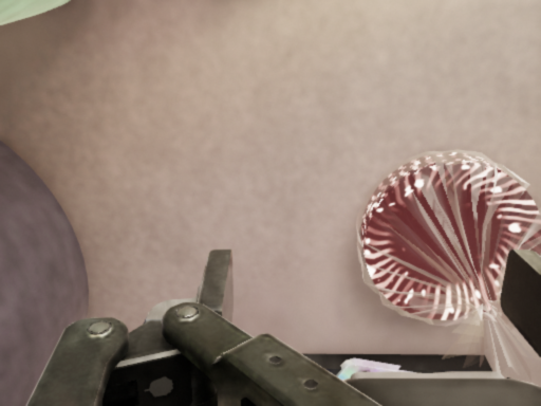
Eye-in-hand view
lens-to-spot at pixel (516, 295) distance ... 15.1 cm
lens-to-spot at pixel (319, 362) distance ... 54.0 cm
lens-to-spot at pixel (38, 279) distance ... 43.1 cm
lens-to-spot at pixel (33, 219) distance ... 45.6 cm
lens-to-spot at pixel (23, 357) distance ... 38.9 cm
